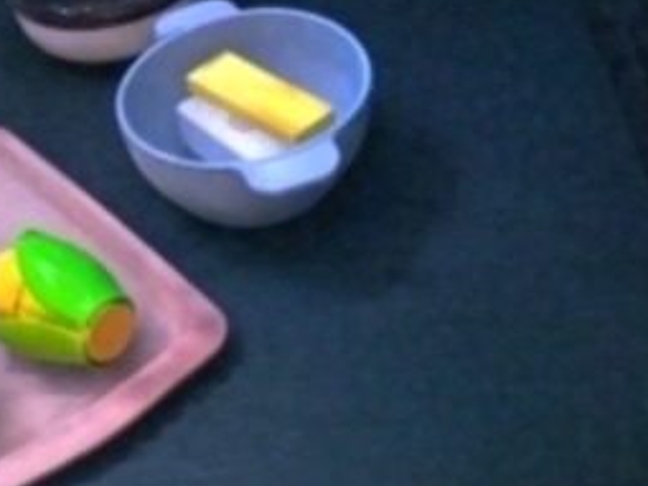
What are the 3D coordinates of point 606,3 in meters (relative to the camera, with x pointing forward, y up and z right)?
(0.703, 0.125, 0.147)

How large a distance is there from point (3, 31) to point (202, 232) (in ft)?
0.755

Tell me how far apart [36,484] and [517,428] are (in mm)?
188

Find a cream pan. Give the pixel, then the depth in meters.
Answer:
[120, 49], 0.692 meters

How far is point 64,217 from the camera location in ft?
2.013

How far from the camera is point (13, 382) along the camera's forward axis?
21.16 inches

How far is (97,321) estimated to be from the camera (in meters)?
0.515

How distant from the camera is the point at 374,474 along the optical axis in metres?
0.489

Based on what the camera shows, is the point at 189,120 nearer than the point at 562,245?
No

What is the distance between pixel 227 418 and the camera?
51.5 cm

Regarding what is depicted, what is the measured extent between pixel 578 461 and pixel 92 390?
0.641ft

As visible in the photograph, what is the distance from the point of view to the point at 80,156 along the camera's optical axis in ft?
2.140

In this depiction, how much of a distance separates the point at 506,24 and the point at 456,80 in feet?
0.178

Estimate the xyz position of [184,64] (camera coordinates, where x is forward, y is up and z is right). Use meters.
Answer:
(0.637, 0.088, -0.069)

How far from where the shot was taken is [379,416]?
509mm

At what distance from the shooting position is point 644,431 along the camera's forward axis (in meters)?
0.493

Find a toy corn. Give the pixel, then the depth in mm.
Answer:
(47,334), 517 mm
